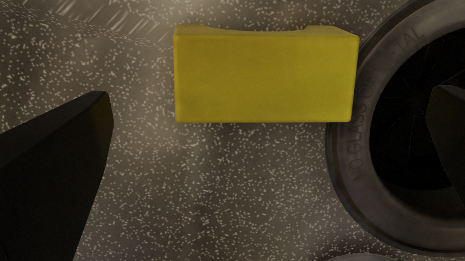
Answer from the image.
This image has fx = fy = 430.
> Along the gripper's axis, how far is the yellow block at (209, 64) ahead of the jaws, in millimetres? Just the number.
29
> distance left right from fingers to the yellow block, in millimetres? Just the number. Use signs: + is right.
-17
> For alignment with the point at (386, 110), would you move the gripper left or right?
right
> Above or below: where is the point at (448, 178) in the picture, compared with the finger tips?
below
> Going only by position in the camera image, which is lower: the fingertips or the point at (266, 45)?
the fingertips
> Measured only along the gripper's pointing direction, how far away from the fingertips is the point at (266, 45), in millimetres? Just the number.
31
